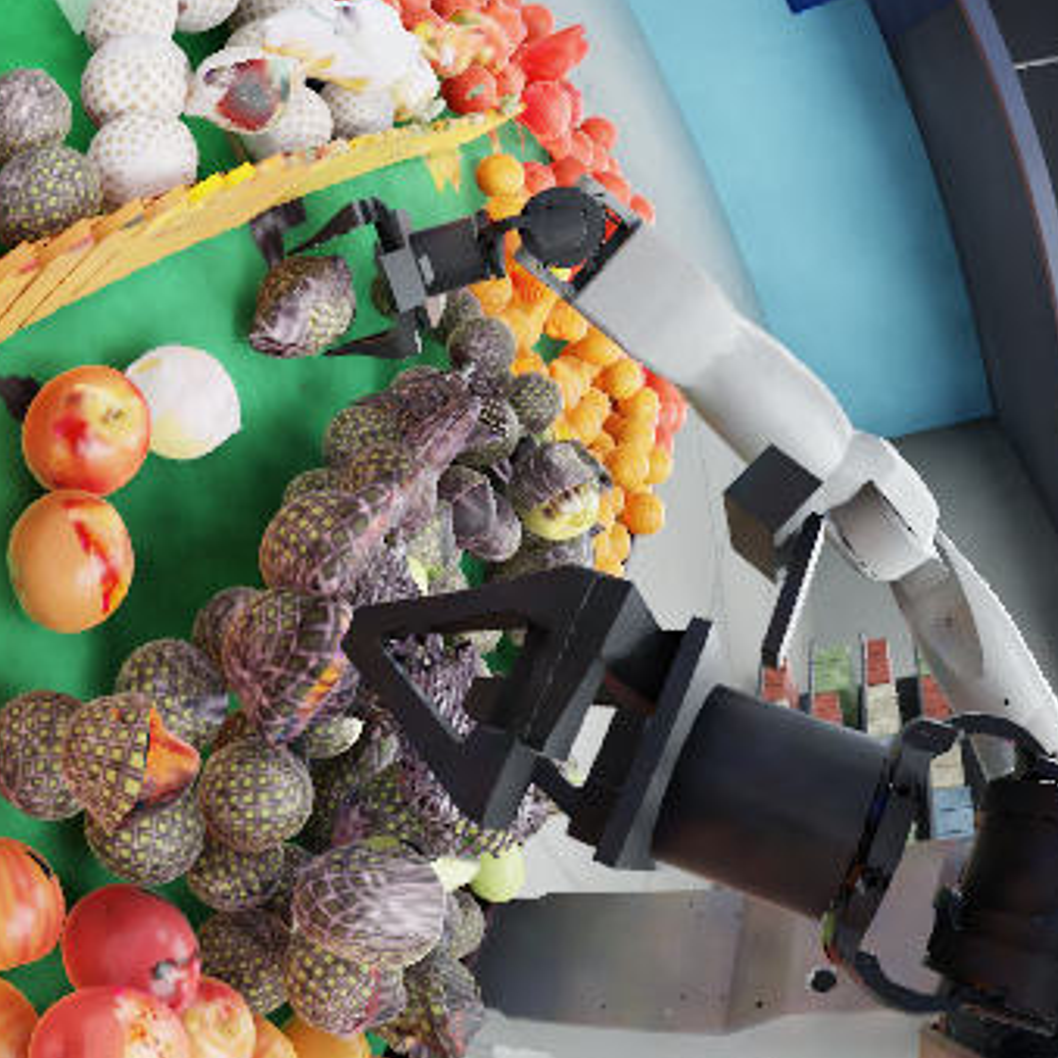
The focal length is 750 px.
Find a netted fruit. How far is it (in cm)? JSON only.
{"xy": [285, 675], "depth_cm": 38.6}
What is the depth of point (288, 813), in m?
0.403
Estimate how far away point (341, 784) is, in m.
0.540
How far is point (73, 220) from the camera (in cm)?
35.4
